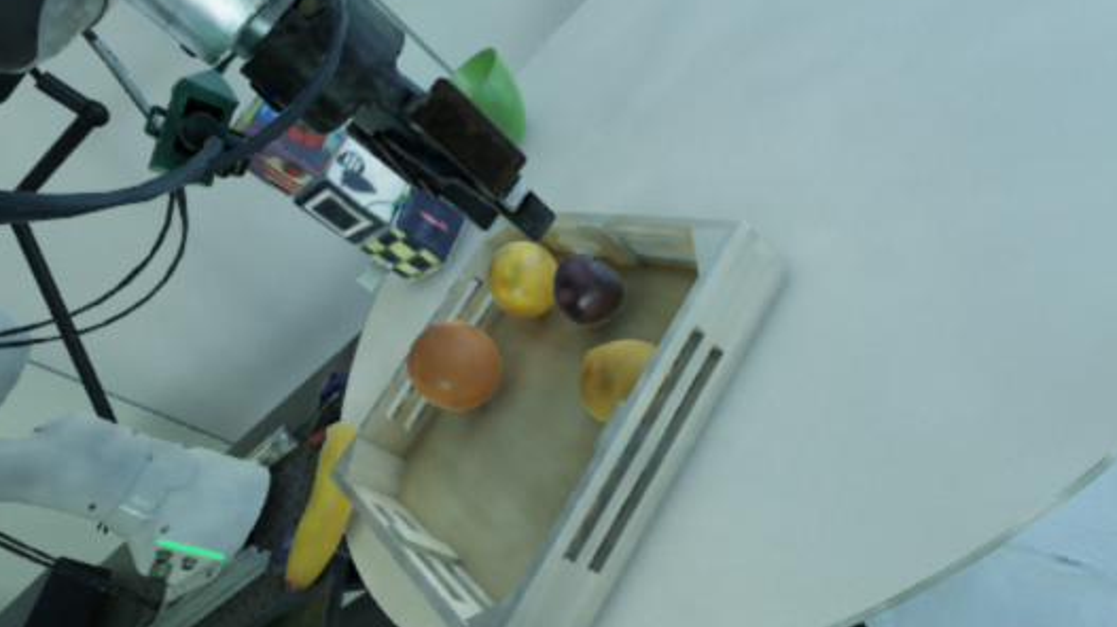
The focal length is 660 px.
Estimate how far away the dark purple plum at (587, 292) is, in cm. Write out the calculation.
True size ≈ 5.3 cm
Opposite edges: (559, 264), (612, 317)
Size in the image = √((612 − 559)² + (317 − 264)²) = 75 px
Distance = focal length × true size / size in the image = 660 × 5.3 / 75 = 46.6 cm
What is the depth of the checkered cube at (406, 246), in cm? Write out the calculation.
True size ≈ 7.1 cm
Opposite edges: (384, 228), (434, 269)
Size in the image = √((434 − 384)² + (269 − 228)²) = 65 px
Distance = focal length × true size / size in the image = 660 × 7.1 / 65 = 72.1 cm
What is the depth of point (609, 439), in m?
0.356
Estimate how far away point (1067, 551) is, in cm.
115.3
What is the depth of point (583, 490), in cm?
34.9
